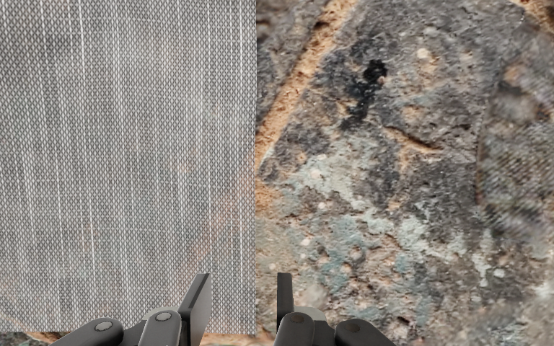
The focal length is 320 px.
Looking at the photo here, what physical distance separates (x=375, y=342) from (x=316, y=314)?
2.9 centimetres

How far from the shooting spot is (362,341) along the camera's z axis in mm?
101

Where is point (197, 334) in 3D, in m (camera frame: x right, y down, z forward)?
(-0.033, 0.067, 0.133)

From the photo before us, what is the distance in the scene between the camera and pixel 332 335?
0.11 metres

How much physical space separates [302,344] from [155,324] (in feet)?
0.17

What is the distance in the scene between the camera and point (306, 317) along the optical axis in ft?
0.38

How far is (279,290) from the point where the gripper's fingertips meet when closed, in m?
0.03

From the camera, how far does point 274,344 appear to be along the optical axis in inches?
4.00

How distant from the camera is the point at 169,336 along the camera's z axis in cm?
10.4

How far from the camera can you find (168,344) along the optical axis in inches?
3.93

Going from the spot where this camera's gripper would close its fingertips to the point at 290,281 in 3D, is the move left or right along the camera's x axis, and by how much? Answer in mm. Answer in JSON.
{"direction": "right", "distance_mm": 22}

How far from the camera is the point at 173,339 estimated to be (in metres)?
0.10

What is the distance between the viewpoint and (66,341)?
101mm

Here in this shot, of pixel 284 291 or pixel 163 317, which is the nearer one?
pixel 163 317

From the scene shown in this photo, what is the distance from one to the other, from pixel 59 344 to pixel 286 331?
0.231 feet

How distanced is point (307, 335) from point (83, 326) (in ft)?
0.25

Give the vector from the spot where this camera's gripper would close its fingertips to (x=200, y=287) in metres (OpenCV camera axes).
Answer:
(-0.017, -0.009, -0.020)

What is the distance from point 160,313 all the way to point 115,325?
1.5 cm

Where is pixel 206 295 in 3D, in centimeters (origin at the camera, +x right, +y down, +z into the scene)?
(-3.3, 5.7, 15.0)

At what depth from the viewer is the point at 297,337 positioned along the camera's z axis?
0.10 metres

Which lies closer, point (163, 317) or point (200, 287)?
point (163, 317)

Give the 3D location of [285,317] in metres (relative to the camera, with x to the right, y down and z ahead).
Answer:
(0.003, 0.052, 0.116)

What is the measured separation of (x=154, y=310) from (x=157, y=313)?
14 mm

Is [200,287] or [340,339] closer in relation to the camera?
[340,339]
